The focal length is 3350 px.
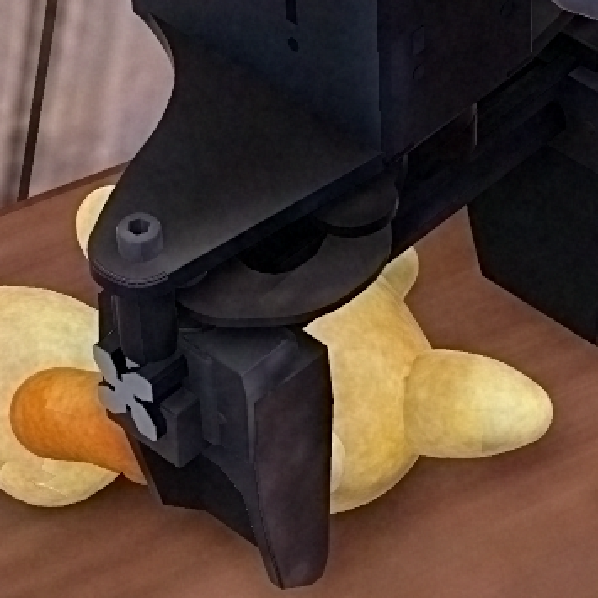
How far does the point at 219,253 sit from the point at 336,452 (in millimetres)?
56

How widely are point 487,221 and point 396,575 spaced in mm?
52

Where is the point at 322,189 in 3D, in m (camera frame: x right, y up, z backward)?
(0.003, 0.013, -0.403)

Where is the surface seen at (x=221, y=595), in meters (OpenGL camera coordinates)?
(-0.011, -0.042, -0.473)

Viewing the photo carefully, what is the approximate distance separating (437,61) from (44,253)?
0.136m

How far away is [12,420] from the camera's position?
0.464m

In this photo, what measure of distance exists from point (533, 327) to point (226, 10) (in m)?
0.113

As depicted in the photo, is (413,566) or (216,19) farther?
(413,566)

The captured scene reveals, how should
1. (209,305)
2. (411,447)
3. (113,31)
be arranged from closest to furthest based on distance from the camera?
(209,305), (411,447), (113,31)

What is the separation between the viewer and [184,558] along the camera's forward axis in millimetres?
478

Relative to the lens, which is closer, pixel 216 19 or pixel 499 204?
pixel 216 19

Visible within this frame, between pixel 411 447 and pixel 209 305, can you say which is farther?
pixel 411 447

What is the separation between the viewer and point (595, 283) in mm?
462

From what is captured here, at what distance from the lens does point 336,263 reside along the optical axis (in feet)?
1.333

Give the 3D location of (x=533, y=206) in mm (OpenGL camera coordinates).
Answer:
(32, 13, -462)

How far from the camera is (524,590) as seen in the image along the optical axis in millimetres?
472

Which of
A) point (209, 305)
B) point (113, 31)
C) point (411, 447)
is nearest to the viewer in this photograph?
point (209, 305)

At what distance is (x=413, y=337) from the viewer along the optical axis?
0.470 metres

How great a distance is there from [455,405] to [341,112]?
66 millimetres

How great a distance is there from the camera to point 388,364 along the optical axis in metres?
0.464

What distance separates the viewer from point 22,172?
534 millimetres

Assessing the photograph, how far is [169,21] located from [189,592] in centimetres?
9.1

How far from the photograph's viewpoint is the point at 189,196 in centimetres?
40.3
